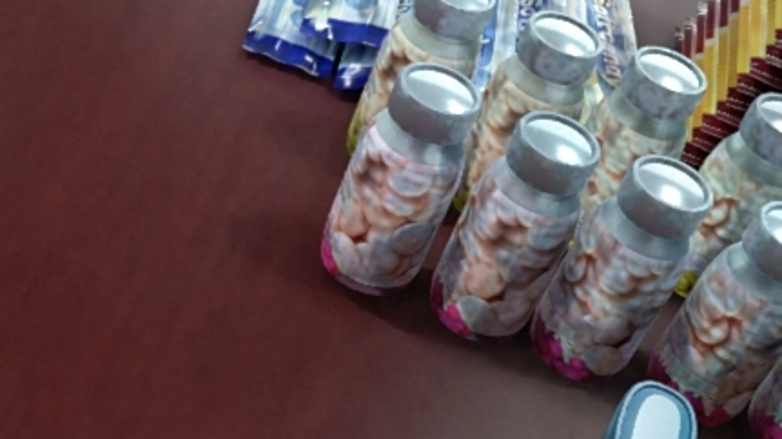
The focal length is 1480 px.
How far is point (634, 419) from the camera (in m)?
0.40
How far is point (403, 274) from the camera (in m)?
0.52
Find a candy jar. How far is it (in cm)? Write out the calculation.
Location: (381, 169)
Edges: (341, 185), (438, 227)
Apparent span = sqrt((438 - 341)^2 + (227 - 185)^2) = 106 px
True span ≈ 3.6 cm
Distance from the camera = focal length * true span / apparent span = 1480 * 3.6 / 106 = 50.3 cm
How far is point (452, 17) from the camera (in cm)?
52.3
